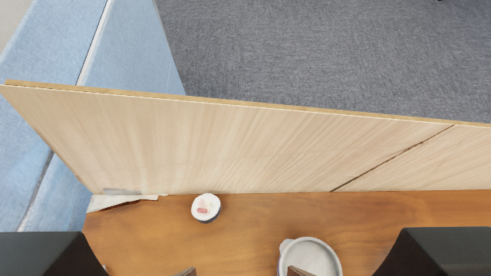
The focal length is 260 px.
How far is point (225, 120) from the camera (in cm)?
18.8
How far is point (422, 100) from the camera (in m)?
1.311
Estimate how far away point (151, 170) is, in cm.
26.9
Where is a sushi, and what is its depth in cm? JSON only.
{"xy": [201, 208], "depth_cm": 30.4}
